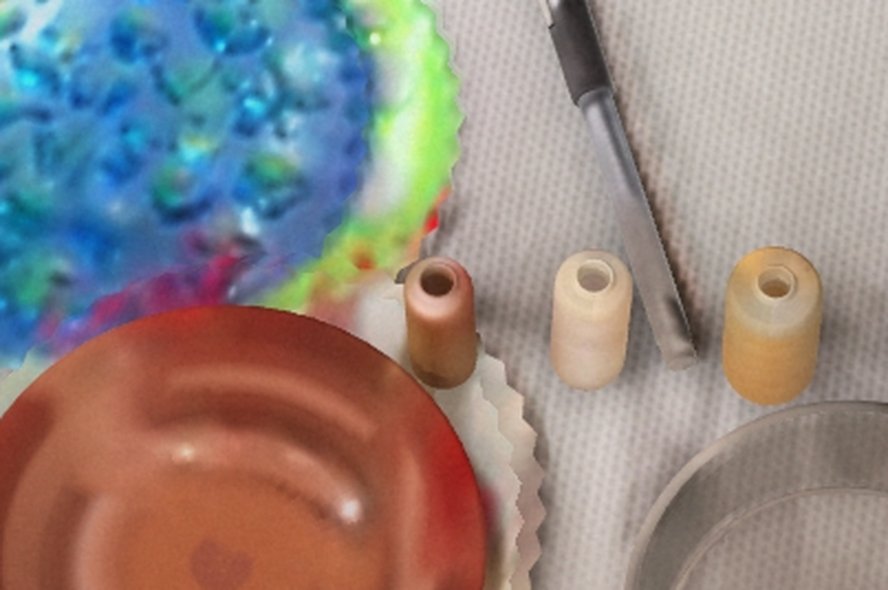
Prompt: Does the cream thread spool located at column 580, row 282 surpass 1 centimetre in width? Write 1 for yes and 0 for no.
Response: 1

Prompt: With the gripper opened to 1.3 centimetres, will the yellow thread spool located at column 778, row 373 fit between the fingers? Write 1 for yes and 0 for no.
Response: 0

